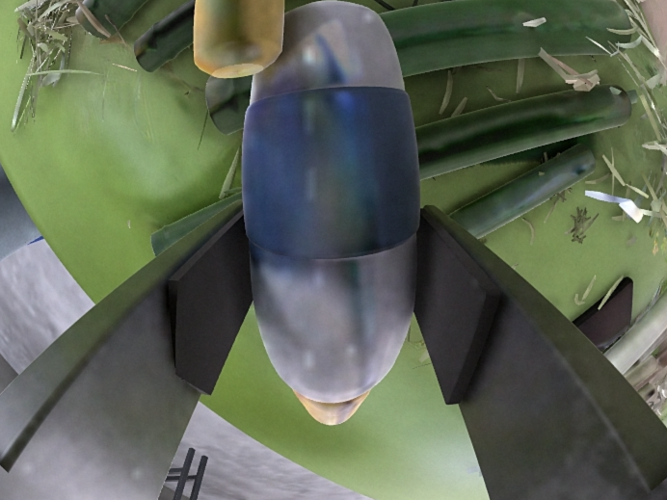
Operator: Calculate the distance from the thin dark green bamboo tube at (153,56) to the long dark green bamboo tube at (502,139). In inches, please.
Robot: Roughly 7.1 inches in a straight line.
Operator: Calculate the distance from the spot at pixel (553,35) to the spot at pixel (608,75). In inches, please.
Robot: Roughly 3.6 inches in a straight line.
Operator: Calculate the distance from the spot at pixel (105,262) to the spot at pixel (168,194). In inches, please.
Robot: Roughly 3.5 inches in a straight line.
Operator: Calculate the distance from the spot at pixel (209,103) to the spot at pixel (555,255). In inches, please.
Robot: Roughly 9.5 inches in a straight line.
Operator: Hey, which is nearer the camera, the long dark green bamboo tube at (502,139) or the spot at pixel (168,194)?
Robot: The long dark green bamboo tube at (502,139) is in front.
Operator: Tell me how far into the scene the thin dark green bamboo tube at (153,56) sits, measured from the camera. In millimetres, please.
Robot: About 112 millimetres.
